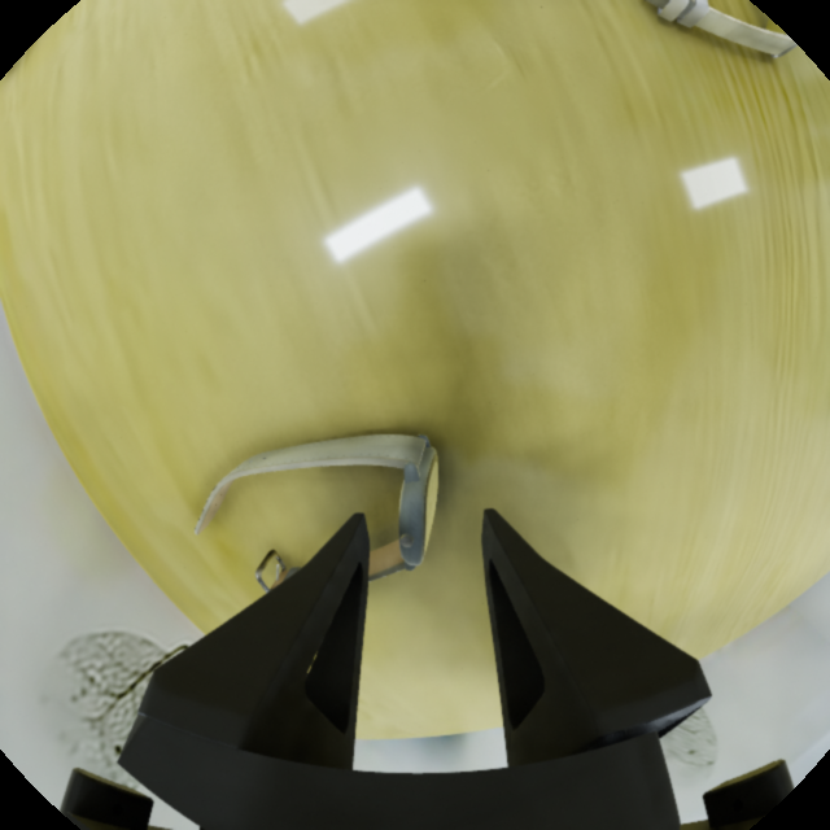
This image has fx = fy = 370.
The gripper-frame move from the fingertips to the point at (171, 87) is 86 millimetres left, 146 millimetres up and 33 millimetres forward.
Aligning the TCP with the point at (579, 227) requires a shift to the right.
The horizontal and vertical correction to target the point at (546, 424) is 41 millimetres right and 22 millimetres up.
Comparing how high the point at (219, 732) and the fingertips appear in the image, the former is lower.
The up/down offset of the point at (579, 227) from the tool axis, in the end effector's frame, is 86 millimetres up.
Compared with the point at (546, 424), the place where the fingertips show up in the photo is lower.
